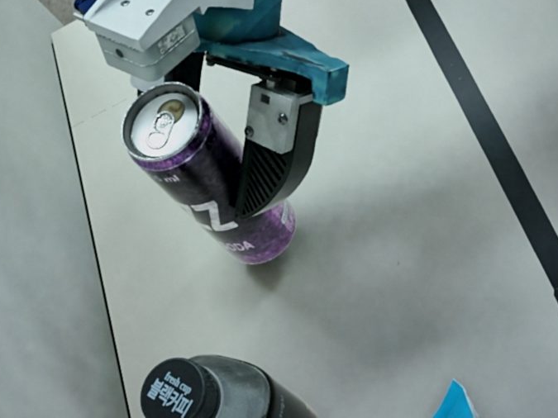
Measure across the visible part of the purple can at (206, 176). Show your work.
True size ~ 5.5 cm
Endpoints: (179, 205), (241, 142)
Size in the image = sqrt((241 - 179)**2 + (205 - 142)**2) = 88 px
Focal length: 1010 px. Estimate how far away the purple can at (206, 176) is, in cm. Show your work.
Depth = focal length * true size / size in the image = 1010 * 5.5 / 88 = 63.1 cm
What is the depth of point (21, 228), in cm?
69.4
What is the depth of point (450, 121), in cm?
71.7
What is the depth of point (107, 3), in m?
0.547
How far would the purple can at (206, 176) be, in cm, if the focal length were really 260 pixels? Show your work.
Depth = focal length * true size / size in the image = 260 * 5.5 / 88 = 16.2 cm
